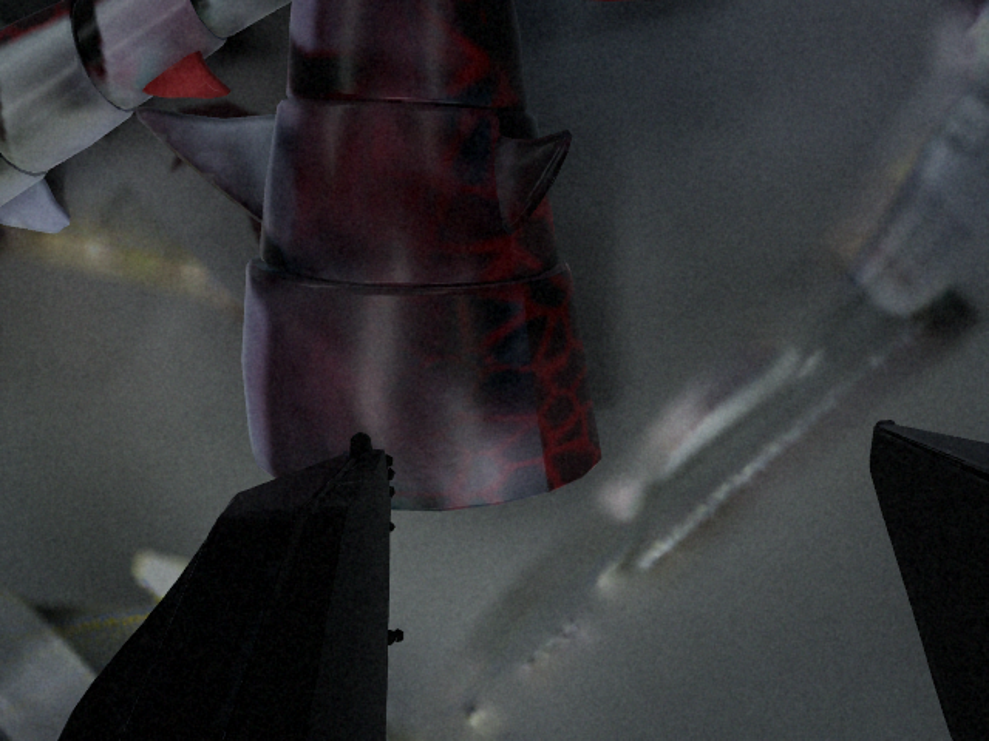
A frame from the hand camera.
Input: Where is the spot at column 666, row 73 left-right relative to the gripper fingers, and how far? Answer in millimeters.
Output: 15 mm to the right.
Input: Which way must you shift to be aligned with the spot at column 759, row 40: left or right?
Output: Right.
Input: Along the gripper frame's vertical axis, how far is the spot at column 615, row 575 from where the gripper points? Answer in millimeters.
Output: 66 mm down.
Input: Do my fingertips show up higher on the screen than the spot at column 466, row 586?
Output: Yes.
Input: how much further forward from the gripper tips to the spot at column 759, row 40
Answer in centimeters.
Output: 7.8 cm.
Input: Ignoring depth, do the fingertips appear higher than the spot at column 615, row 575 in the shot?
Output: Yes.
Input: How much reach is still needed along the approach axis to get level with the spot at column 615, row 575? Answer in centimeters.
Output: 5.8 cm.
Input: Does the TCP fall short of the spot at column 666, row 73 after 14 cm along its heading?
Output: No.
